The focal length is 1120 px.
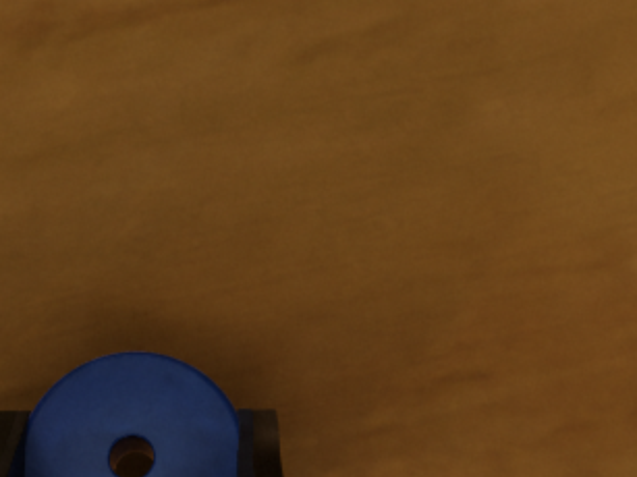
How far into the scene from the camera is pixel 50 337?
0.678ft

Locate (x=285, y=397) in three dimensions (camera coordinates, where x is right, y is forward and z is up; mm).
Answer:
(-6, 210, -30)

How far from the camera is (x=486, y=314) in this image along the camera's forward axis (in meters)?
0.214

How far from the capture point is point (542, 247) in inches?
8.48

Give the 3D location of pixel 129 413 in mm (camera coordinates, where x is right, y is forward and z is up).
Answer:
(-31, 181, -29)

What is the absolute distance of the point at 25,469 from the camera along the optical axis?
0.175 meters

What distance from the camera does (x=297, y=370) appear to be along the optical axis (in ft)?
0.691

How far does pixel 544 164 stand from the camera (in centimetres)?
21.6

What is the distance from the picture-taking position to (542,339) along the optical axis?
0.706 feet

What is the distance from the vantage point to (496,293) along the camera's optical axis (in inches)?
8.44

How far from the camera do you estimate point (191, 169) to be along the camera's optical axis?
0.688ft
